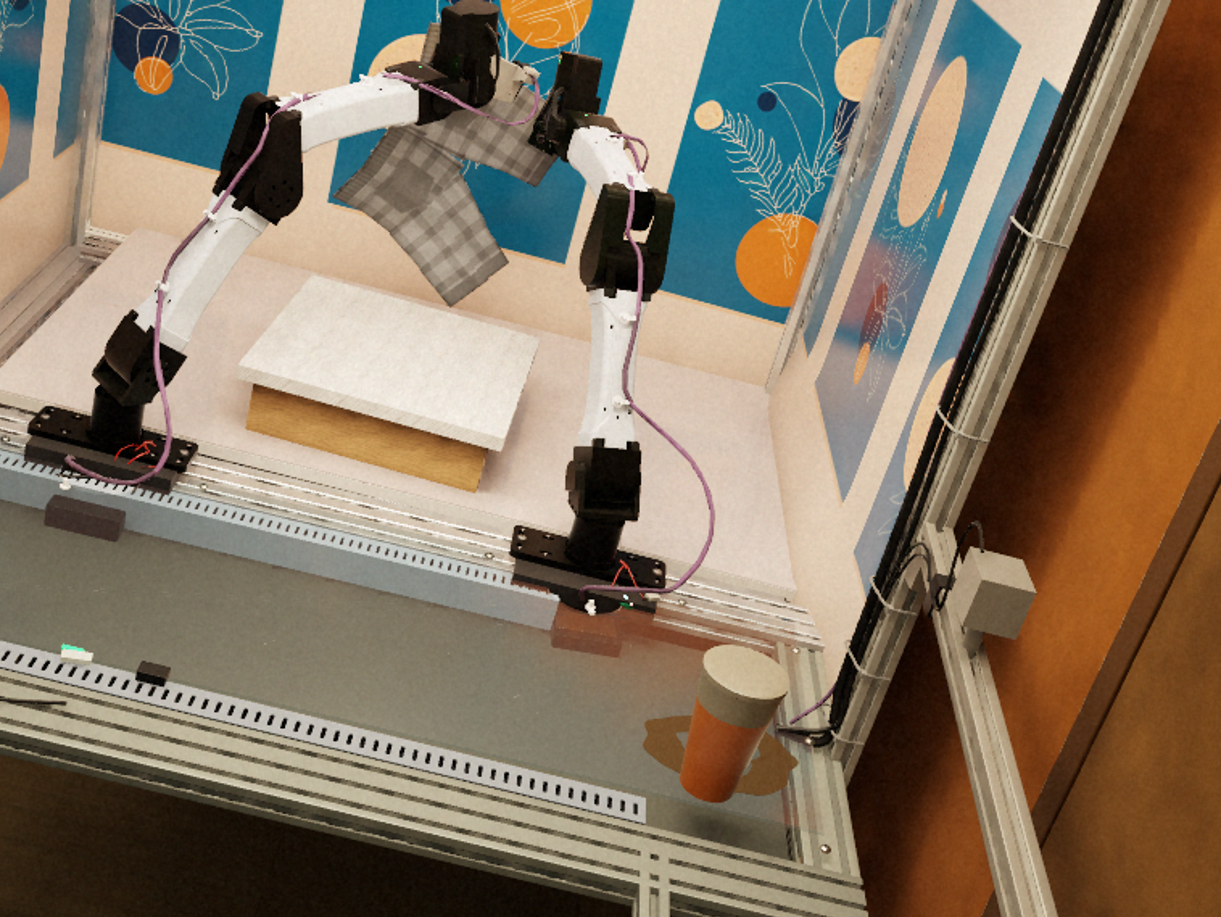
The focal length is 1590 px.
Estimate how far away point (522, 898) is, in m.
2.602
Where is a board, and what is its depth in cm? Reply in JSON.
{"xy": [366, 405], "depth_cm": 206.2}
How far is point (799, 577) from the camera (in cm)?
210.8
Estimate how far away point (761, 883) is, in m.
1.557
